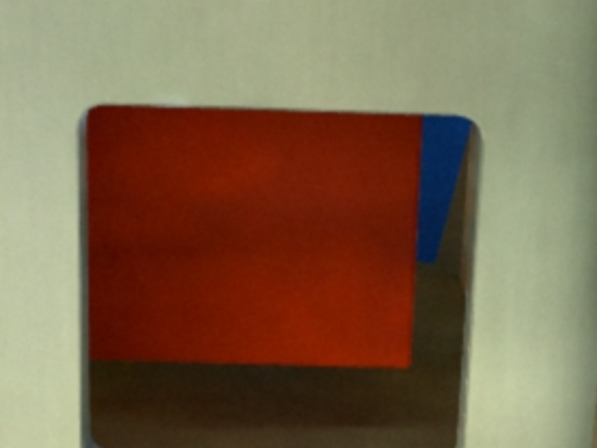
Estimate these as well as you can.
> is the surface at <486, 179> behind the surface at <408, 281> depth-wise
Nope.
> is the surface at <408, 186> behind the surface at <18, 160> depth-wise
Yep.
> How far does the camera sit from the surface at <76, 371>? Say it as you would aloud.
One hundred thirty-nine millimetres.
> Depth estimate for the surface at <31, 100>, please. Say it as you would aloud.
One hundred thirty-three millimetres.
